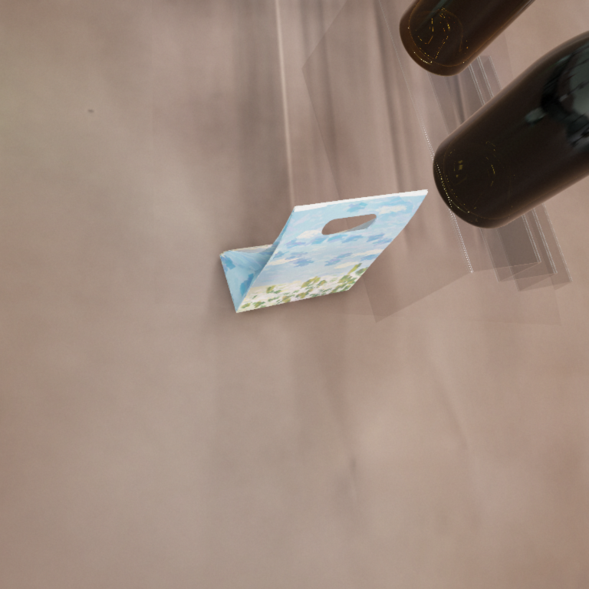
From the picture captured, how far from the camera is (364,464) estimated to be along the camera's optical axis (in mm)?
619

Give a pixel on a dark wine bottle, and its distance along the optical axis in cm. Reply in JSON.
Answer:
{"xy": [544, 154], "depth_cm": 45.9}

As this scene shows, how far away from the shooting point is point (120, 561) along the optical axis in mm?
513

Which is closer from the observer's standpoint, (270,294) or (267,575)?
(267,575)

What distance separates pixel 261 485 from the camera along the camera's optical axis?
0.574 metres

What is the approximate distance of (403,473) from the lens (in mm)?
632

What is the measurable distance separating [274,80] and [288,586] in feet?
1.585

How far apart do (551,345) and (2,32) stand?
628 mm

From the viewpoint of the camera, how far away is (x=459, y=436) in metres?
0.669

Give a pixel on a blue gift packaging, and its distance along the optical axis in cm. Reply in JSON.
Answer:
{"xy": [314, 269], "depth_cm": 59.0}

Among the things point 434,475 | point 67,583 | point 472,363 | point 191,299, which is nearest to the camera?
point 67,583

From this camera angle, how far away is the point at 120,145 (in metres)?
0.617

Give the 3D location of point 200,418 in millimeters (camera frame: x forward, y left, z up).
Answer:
(571, 78, -103)

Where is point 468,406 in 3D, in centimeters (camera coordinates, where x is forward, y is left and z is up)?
(68.5, -17.4, -11.1)

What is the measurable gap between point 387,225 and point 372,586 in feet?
1.005

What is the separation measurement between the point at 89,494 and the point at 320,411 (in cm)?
20.8

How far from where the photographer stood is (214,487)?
1.830 feet

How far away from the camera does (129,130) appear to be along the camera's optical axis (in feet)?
2.053
